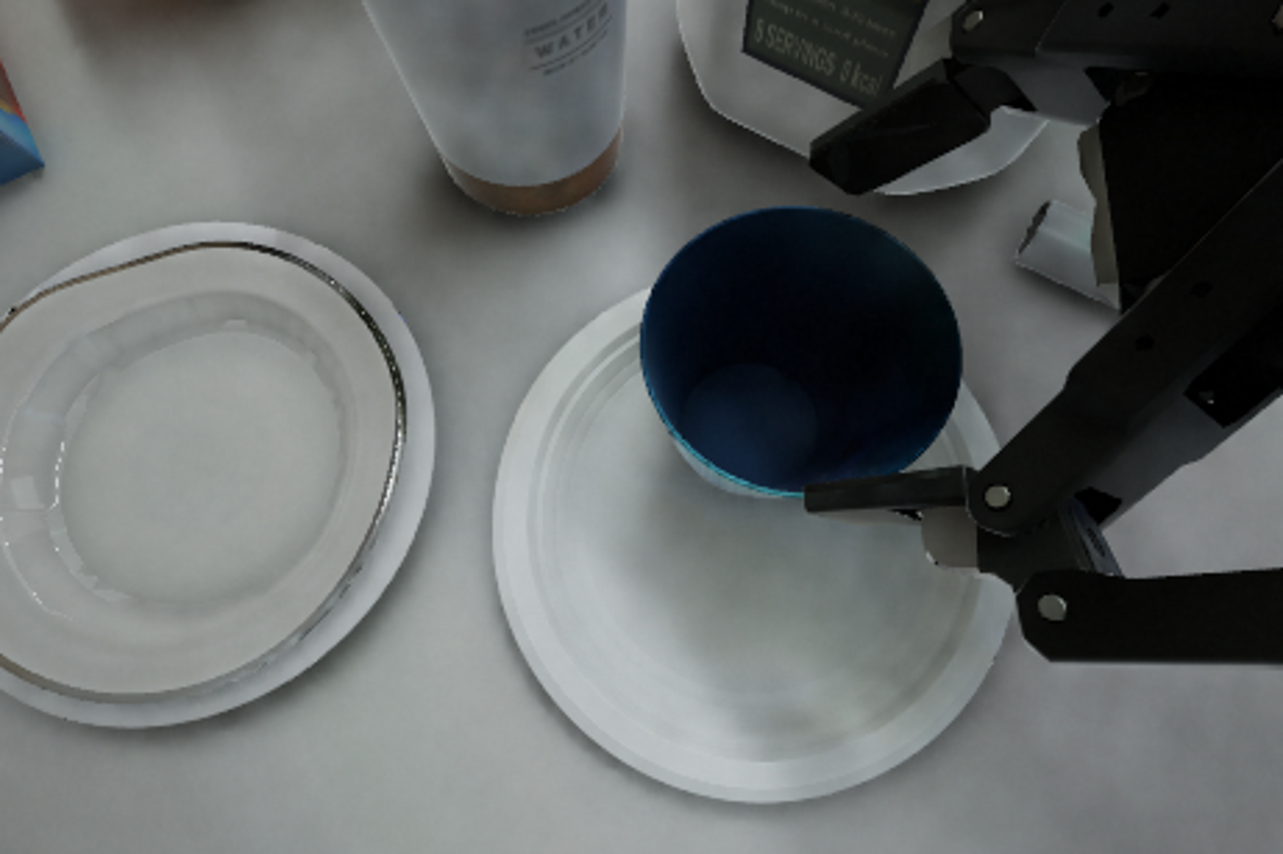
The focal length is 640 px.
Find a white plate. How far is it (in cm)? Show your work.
Pixel: (73, 543)
Edges: (166, 251), (166, 701)
Size in the image = 701 - 251 = 450 px
True size ~ 15.7 cm
Depth = focal length * true size / size in the image = 640 * 15.7 / 450 = 22.3 cm
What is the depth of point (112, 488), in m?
0.227
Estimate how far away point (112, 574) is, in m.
0.220
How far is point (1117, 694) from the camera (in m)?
0.218
